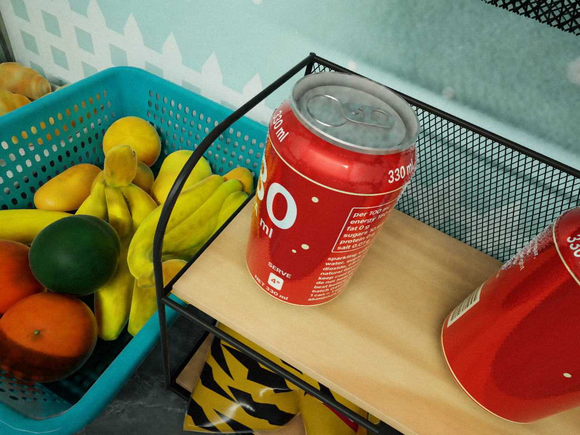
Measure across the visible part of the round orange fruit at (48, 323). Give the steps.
True size ≈ 6.8 cm
Edges: (48, 291), (48, 382)
Apparent size = 382 − 291 = 91 px
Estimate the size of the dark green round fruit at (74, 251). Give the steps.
True size ≈ 6.7 cm
Edges: (64, 293), (84, 214)
Apparent size = √((84 − 64)² + (293 − 214)²) = 81 px
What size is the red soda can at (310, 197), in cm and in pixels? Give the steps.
True size ≈ 12.0 cm
Edges: (258, 285), (379, 83)
Apparent size = √((379 − 258)² + (285 − 83)²) = 235 px
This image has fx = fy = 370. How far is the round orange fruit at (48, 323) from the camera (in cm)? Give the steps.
Distance from the camera = focal length × true size ÷ apparent size = 370 × 6.8 ÷ 91 = 27.6 cm
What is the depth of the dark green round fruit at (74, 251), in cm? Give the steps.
Distance from the camera = focal length × true size ÷ apparent size = 370 × 6.7 ÷ 81 = 30.6 cm
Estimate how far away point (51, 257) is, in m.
0.289
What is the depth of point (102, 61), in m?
0.521
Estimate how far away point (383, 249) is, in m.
0.260
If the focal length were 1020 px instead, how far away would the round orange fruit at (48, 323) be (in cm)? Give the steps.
Distance from the camera = focal length × true size ÷ apparent size = 1020 × 6.8 ÷ 91 = 76.2 cm
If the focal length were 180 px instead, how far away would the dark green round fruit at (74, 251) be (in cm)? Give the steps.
Distance from the camera = focal length × true size ÷ apparent size = 180 × 6.7 ÷ 81 = 14.9 cm
